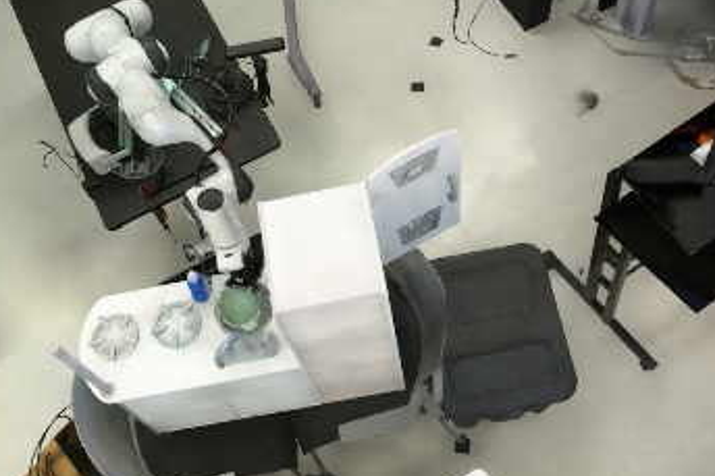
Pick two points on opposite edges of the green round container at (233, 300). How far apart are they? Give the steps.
Physical span ≈ 11.3 cm
Opposite edges: (218, 303), (259, 313)
Apparent span = sqrt((259 - 218)^2 + (313 - 303)^2) = 42 px
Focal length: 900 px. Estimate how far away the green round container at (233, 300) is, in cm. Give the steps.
Distance from the camera = focal length * physical span / apparent span = 900 * 11.3 / 42 = 242.1 cm
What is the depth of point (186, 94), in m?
2.856
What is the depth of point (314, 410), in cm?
271.3
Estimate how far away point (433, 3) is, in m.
3.823
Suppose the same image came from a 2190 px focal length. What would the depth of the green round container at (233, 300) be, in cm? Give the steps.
Distance from the camera = focal length * physical span / apparent span = 2190 * 11.3 / 42 = 589.2 cm
